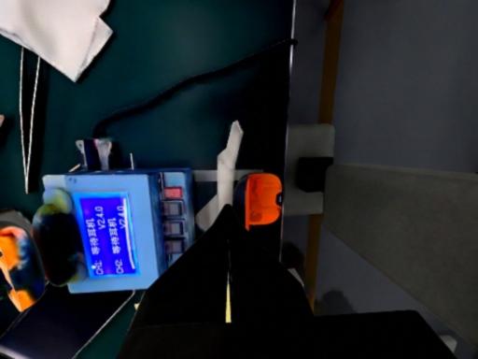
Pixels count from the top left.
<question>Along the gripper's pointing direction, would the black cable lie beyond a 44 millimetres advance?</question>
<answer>yep</answer>
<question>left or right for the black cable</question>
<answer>right</answer>
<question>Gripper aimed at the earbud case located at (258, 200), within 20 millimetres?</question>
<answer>nope</answer>
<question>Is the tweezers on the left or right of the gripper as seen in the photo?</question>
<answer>left</answer>
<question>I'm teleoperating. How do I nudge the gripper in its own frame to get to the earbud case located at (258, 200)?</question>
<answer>31 millimetres to the right, then 22 millimetres down, then 38 millimetres forward</answer>
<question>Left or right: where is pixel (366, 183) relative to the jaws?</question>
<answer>right</answer>
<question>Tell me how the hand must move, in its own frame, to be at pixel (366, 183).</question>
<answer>230 millimetres to the right, then 59 millimetres down, then 118 millimetres forward</answer>
